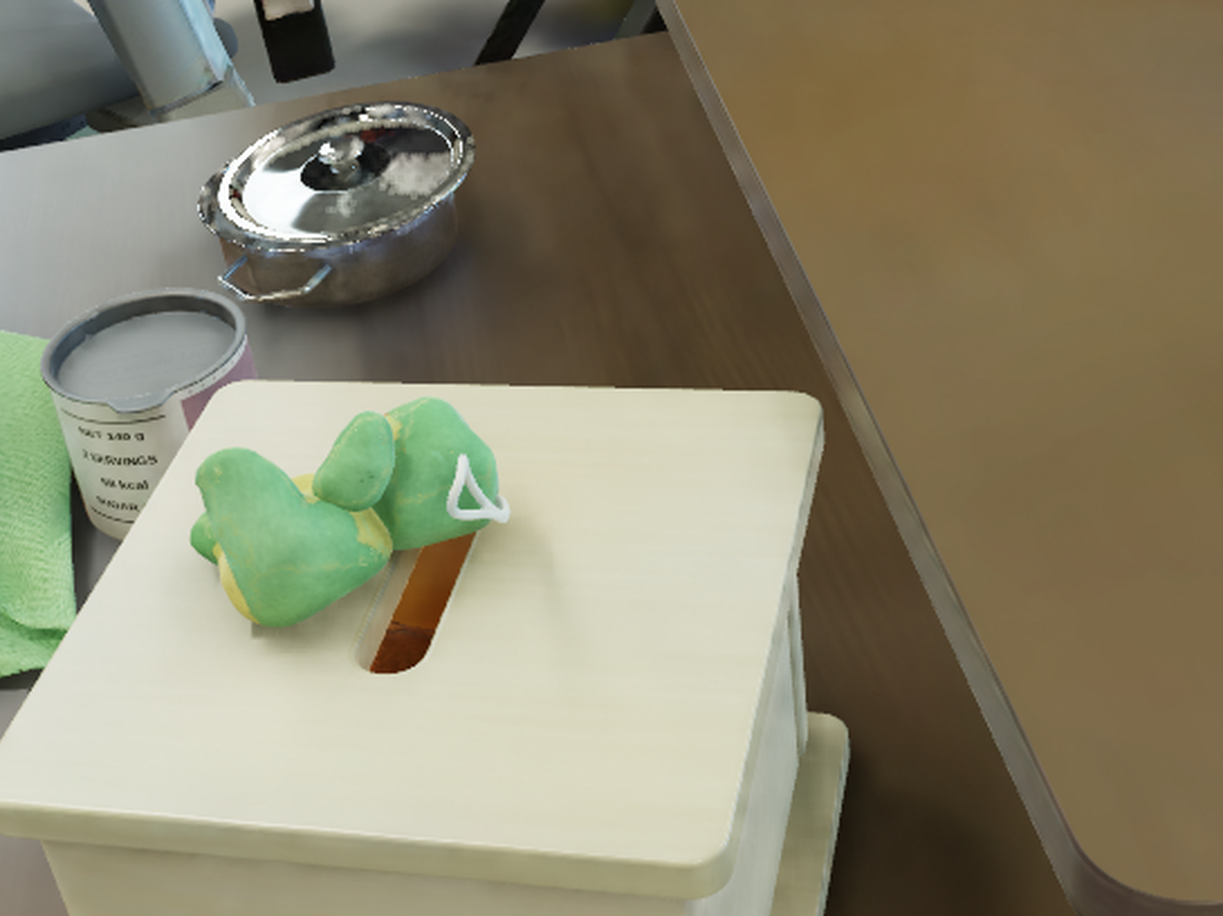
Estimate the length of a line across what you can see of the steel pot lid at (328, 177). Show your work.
Real size ≈ 9.7 cm
Opposite edges: (220, 204), (473, 141)
Size in pixels = √((473 − 220)² + (204 − 141)²) = 261 px
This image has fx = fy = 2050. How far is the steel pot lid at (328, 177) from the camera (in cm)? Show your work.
Distance from the camera = focal length × real size ÷ size in pixels = 2050 × 9.7 ÷ 261 = 76.2 cm
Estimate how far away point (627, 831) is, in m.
0.37
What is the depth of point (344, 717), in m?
0.41
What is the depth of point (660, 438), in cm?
46.6
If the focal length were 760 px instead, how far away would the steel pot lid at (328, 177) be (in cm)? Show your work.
Distance from the camera = focal length × real size ÷ size in pixels = 760 × 9.7 ÷ 261 = 28.2 cm
